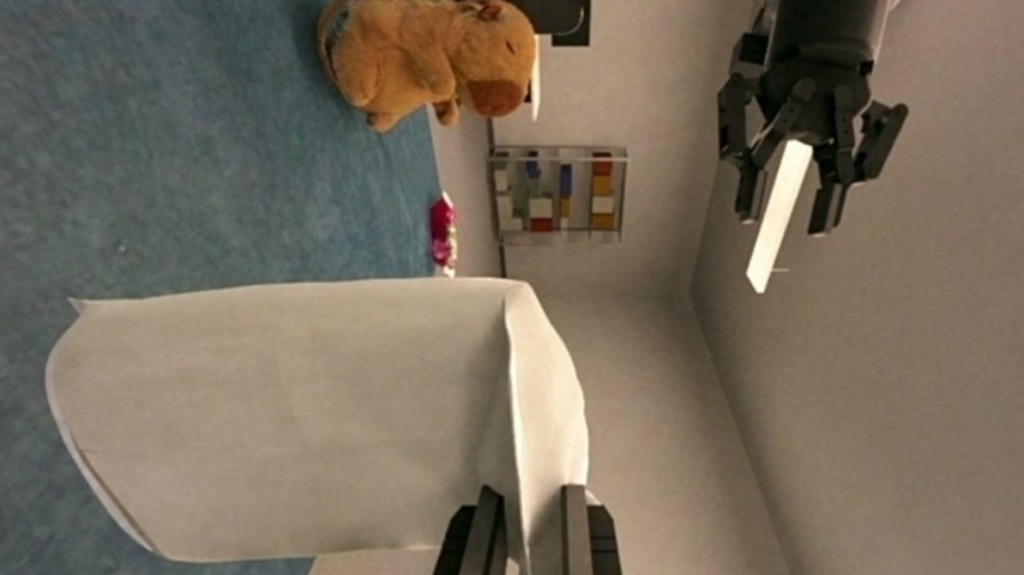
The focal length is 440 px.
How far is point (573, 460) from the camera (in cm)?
12.9
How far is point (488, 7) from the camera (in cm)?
43.3
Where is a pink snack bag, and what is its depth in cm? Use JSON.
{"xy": [438, 219], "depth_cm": 85.5}
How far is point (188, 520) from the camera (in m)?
0.136
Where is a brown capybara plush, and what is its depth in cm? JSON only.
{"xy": [398, 74], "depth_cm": 47.0}
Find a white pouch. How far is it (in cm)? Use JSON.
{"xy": [283, 418], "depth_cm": 11.5}
